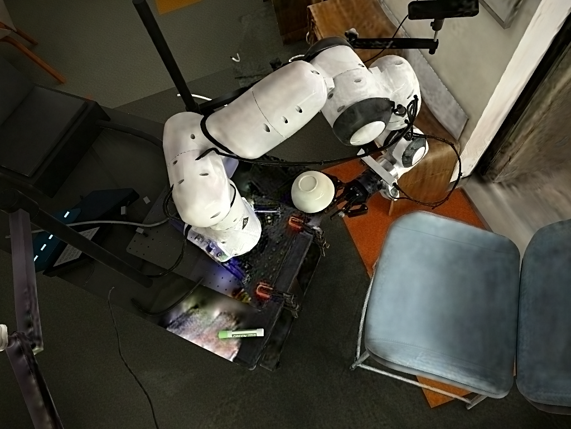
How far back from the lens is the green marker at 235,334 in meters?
0.950 metres
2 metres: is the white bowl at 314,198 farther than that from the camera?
Nope
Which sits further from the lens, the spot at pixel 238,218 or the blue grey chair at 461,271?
The blue grey chair at 461,271
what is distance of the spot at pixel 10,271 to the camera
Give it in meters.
2.019 metres
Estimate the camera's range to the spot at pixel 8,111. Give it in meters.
1.260 metres
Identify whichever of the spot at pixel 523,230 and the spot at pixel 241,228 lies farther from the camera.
The spot at pixel 523,230
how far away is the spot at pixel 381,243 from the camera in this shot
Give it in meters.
1.831 metres
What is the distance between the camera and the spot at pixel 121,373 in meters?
1.710 metres
